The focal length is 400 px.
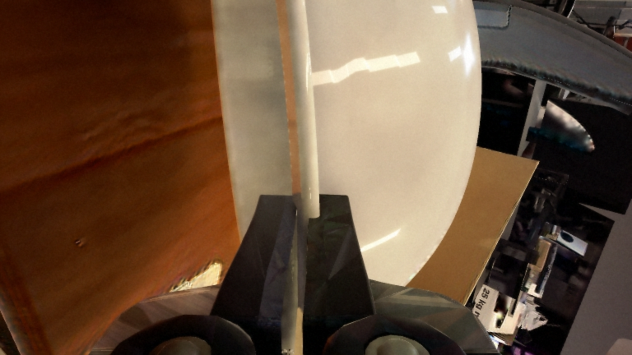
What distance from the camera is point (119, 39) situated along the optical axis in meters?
0.210

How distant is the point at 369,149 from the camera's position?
0.076m

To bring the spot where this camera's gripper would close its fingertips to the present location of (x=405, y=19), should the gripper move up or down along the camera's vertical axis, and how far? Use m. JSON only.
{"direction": "up", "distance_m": 0.043}

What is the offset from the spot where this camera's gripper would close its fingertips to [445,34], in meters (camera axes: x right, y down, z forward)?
(0.030, -0.044, 0.010)

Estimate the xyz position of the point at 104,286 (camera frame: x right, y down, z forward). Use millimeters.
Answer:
(-127, 65, 242)

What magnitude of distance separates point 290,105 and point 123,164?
20.0 cm

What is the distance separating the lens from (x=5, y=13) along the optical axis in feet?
0.552

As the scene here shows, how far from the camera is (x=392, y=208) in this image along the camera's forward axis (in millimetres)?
85

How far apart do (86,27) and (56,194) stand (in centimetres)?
8.4

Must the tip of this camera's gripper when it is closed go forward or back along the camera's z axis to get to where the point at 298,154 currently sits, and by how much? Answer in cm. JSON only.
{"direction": "back", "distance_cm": 1.7}

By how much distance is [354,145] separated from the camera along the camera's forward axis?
7.3cm

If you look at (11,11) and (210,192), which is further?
(210,192)

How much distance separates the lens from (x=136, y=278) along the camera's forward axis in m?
0.260

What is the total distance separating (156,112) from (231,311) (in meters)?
0.223

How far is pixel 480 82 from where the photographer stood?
0.104 meters

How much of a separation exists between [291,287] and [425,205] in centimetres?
4.9

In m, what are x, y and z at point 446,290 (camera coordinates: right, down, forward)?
(0.114, 0.099, 0.353)

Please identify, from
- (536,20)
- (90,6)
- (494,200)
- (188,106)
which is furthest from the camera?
(536,20)

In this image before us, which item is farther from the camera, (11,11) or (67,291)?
(67,291)

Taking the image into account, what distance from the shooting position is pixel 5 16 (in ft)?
0.553

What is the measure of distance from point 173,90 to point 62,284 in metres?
0.125

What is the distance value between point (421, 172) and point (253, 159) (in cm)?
16.8

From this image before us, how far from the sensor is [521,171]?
1.861 ft

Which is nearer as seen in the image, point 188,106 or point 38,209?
point 38,209

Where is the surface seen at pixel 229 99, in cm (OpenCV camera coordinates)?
(-5.2, -4.7, 24.3)

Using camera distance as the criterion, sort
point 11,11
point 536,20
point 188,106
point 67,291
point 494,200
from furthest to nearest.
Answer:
1. point 536,20
2. point 494,200
3. point 188,106
4. point 67,291
5. point 11,11

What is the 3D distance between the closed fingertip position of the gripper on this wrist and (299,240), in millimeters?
10
